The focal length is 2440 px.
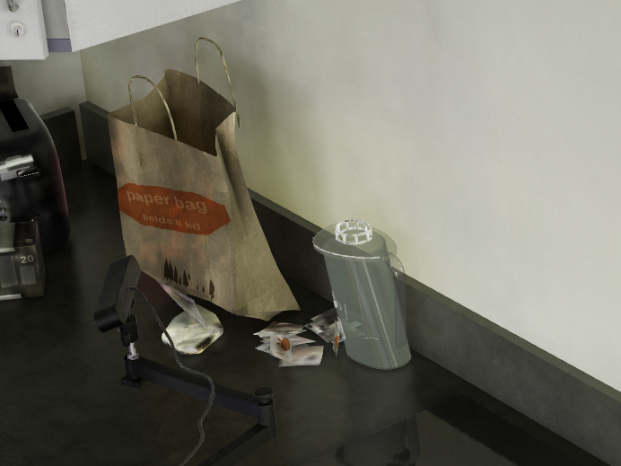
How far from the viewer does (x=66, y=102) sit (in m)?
4.074

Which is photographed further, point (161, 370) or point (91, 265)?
point (91, 265)

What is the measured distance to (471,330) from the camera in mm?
3265

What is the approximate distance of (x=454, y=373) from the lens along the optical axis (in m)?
3.338

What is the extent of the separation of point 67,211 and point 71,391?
0.497m

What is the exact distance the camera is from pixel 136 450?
3234 millimetres

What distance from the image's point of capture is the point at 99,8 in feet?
10.800

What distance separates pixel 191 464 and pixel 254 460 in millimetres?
82

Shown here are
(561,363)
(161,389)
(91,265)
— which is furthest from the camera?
(91,265)

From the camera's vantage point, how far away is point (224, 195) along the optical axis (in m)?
3.380

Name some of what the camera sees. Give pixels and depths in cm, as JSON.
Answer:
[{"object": "crumpled whitish sheet", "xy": [197, 327], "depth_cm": 350.1}, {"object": "black appliance", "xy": [28, 174], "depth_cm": 372.5}, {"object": "small dark box", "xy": [0, 260], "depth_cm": 364.1}, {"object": "translucent plastic container", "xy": [372, 299], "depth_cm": 332.3}, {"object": "paper bag", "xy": [159, 144], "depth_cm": 341.8}, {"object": "lidded container", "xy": [327, 242], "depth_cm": 333.4}]

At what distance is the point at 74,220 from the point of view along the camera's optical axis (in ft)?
12.823

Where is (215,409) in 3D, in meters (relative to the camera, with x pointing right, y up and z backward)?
(-0.128, -0.239, -3.311)

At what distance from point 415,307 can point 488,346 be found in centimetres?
16.4

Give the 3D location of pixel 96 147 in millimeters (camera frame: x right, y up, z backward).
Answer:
(-356, 142, -4078)

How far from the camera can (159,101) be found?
3548 millimetres

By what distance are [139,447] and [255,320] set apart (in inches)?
14.47
